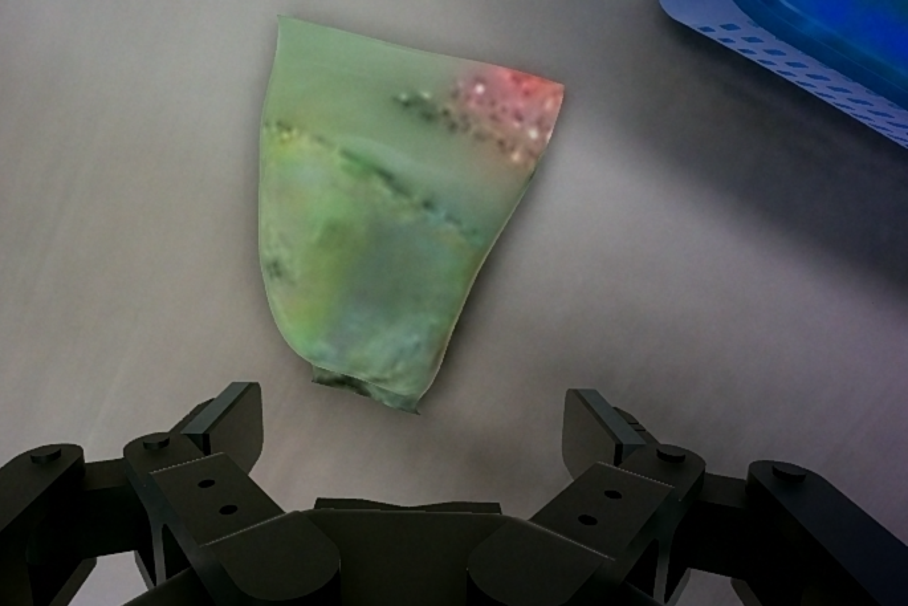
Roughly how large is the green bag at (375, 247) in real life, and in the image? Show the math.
Physical span ≈ 12.9 cm
Edges: (342, 389), (421, 50)
Apparent span = sqrt((421 - 342)^2 + (389 - 50)^2) = 348 px
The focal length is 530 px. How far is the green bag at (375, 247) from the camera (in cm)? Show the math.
Distance = focal length * physical span / apparent span = 530 * 12.9 / 348 = 19.6 cm
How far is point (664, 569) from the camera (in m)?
0.086
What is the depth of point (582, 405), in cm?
13.2
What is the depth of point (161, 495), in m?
0.080
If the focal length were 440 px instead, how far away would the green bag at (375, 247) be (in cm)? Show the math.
Distance = focal length * physical span / apparent span = 440 * 12.9 / 348 = 16.3 cm
